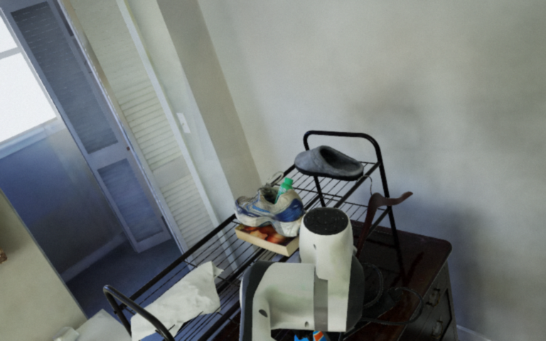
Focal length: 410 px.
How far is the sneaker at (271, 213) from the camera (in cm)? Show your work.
Actual size ≈ 14.7 cm
Opposite edges: (256, 190), (288, 237)
Size in pixels = √((288 - 256)² + (237 - 190)²) = 57 px
Distance from the camera = focal length × actual size / size in pixels = 410 × 14.7 / 57 = 105.7 cm
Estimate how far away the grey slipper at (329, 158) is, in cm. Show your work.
Actual size ≈ 9.5 cm
Opposite edges: (327, 177), (331, 147)
Size in pixels = √((331 - 327)² + (177 - 147)²) = 30 px
Distance from the camera = focal length × actual size / size in pixels = 410 × 9.5 / 30 = 129.8 cm
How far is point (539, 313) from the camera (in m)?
1.543
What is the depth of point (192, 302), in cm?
94.2
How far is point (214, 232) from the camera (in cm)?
120.3
